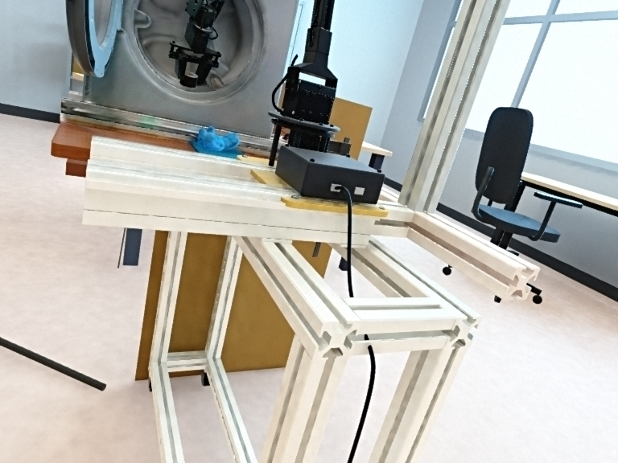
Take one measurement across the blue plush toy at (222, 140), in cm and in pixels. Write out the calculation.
Actual span ≈ 7.4 cm
Edge pixels: (198, 134), (238, 145)
Span in the image = √((238 - 198)² + (145 - 134)²) = 41 px
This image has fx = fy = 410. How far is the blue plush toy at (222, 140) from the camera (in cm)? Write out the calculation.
Distance from the camera = focal length × actual span / span in the image = 410 × 7.4 / 41 = 74.0 cm
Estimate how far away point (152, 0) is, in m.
0.794
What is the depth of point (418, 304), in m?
0.401
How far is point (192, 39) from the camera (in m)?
0.749
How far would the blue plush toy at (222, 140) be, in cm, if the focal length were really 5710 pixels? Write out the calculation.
Distance from the camera = focal length × actual span / span in the image = 5710 × 7.4 / 41 = 1030.6 cm
